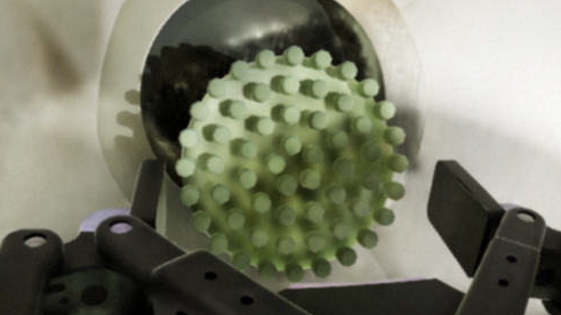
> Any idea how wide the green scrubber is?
60 millimetres.
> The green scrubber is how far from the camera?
139 millimetres.
